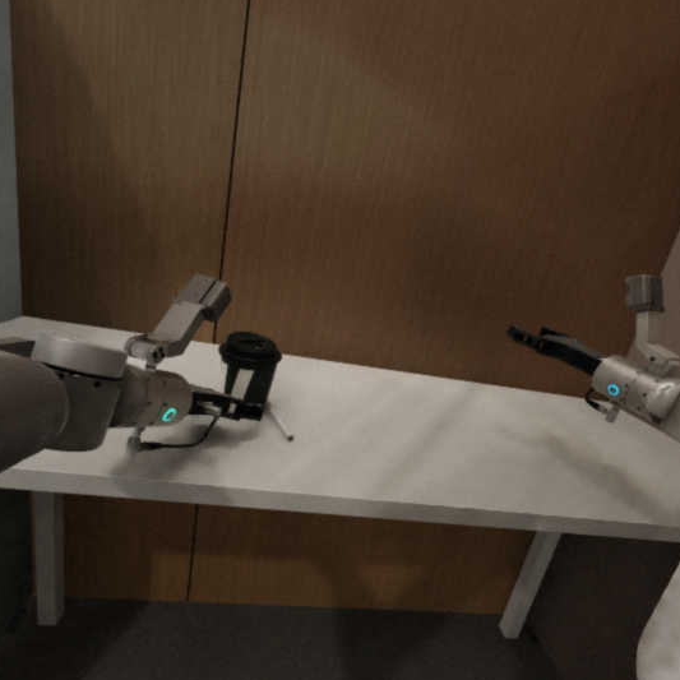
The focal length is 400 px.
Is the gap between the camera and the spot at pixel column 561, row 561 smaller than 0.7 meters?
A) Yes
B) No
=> B)
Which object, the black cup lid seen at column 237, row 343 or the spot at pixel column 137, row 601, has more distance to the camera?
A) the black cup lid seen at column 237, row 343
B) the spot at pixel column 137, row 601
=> B)
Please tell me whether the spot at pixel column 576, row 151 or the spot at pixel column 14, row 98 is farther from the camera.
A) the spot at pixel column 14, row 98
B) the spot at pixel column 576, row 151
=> B)
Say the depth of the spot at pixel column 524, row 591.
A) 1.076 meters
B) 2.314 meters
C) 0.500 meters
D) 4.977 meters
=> A)
